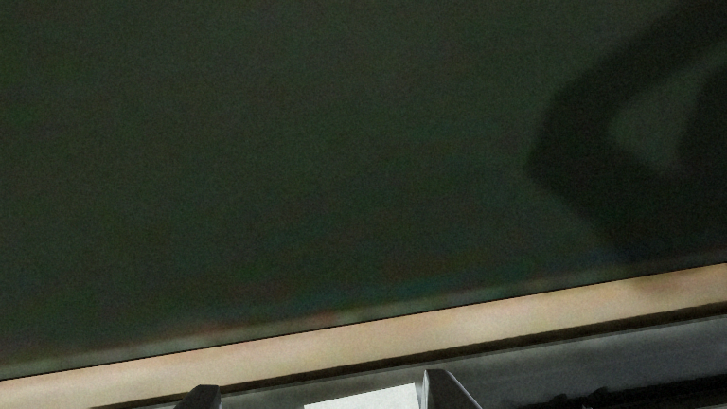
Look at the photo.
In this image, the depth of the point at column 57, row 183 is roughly 17.5 cm.
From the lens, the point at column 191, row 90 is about 17.6 cm away.
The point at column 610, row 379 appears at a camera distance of 17.7 cm.
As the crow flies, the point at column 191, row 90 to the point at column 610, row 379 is 10.3 cm.
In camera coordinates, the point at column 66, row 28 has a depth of 17.5 cm.
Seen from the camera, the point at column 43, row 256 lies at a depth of 17.6 cm.
